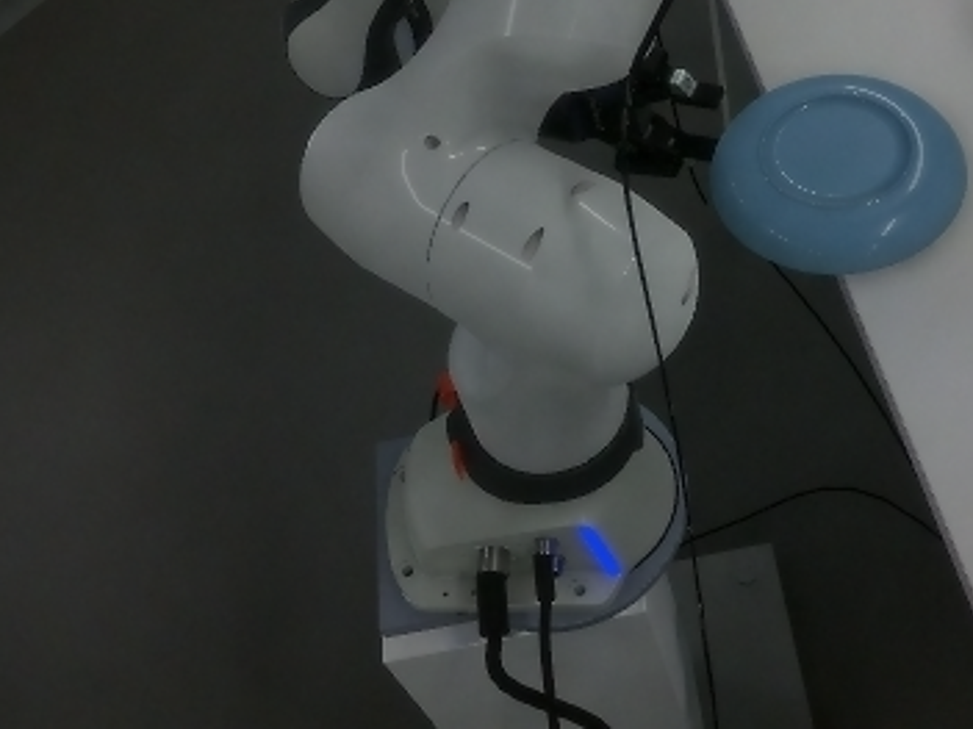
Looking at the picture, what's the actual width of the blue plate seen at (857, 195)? ~195mm
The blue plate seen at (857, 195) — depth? ~935mm
